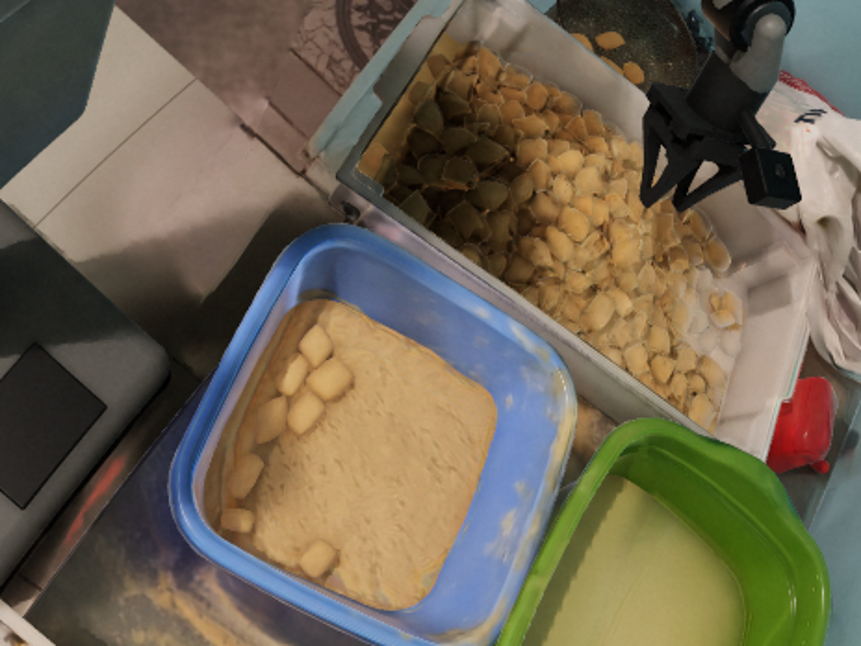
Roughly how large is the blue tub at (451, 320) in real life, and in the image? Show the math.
Actual span ≈ 28.0 cm
Opposite edges: (220, 363), (547, 527)
Span in pixels = √((547 − 220)² + (527 − 363)²) = 366 px
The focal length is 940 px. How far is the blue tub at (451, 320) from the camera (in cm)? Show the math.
Distance = focal length × actual span / span in pixels = 940 × 28.0 / 366 = 71.9 cm
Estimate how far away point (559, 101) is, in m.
0.922
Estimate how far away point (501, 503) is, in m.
0.773
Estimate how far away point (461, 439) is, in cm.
80.5
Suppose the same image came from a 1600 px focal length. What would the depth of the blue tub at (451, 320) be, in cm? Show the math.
Distance = focal length × actual span / span in pixels = 1600 × 28.0 / 366 = 122.4 cm
